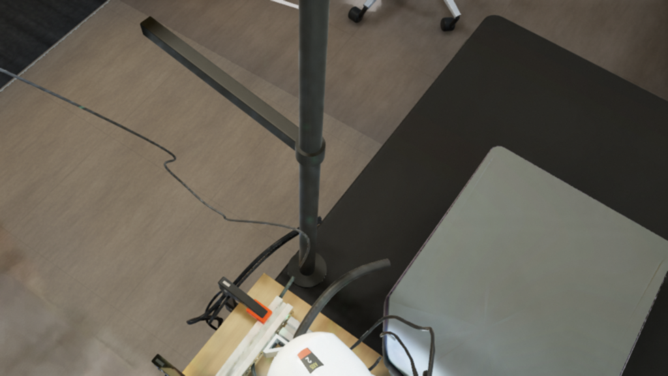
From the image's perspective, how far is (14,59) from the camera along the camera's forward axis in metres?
2.285

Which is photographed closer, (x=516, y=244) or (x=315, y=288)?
(x=516, y=244)

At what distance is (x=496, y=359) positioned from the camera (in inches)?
38.00

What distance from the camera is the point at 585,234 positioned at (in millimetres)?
1082

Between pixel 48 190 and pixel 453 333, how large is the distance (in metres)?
1.562

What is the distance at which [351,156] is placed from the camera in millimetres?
2159

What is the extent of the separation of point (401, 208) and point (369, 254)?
0.126 meters

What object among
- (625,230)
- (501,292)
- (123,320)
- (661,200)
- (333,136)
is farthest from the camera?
(333,136)

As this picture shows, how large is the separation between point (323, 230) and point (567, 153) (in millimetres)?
577

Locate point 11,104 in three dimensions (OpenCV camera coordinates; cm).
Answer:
(-116.5, -30.3, 218.5)

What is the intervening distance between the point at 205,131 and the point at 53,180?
1.749ft

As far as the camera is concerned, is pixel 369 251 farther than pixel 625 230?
Yes

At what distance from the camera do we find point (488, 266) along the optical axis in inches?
41.07

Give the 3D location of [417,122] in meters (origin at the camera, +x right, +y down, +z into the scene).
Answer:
(0.188, -0.148, 1.365)

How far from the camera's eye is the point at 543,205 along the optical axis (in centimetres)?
110.6

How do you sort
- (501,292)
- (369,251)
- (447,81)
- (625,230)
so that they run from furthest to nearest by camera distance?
(447,81) → (369,251) → (625,230) → (501,292)

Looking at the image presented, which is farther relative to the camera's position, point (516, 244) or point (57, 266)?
point (57, 266)

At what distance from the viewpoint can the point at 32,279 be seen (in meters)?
1.867

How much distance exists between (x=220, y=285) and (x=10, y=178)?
1.335 meters

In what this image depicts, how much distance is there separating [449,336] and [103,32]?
6.463 ft

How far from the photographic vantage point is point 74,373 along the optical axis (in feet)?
5.696

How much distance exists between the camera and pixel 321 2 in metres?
0.562

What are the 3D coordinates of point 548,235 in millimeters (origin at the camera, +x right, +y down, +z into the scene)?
(382, 85, 1076)
